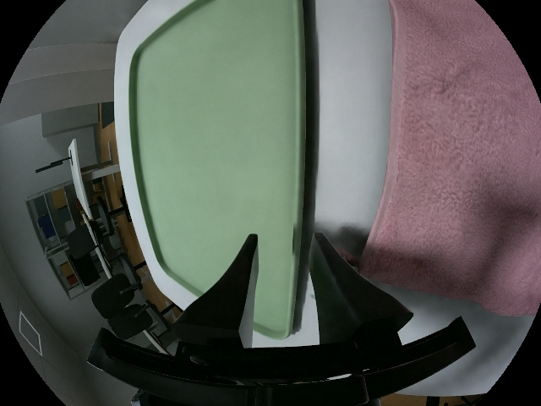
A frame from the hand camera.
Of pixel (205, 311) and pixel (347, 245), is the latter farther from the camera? Yes
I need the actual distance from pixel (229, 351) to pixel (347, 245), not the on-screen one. 0.112 metres
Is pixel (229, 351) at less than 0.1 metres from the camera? Yes
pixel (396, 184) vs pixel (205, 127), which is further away Pixel (205, 127)
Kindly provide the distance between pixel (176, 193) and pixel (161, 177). 0.036 metres
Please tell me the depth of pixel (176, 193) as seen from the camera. 0.219 metres
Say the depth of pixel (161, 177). 0.228 metres
